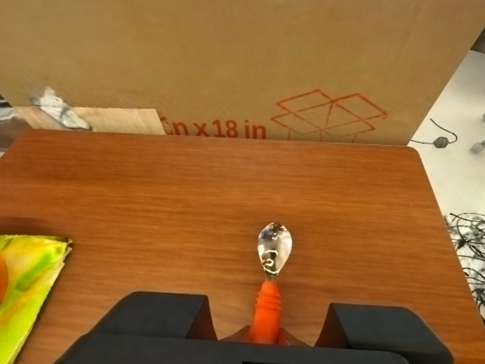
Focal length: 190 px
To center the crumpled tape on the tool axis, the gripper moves 12 in left and 6 in up.
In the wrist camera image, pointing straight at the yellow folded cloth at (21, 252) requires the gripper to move up.
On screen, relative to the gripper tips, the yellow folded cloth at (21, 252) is higher.
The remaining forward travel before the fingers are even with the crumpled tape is 8 in.
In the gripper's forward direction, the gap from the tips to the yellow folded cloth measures 2 in.
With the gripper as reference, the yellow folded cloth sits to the left.
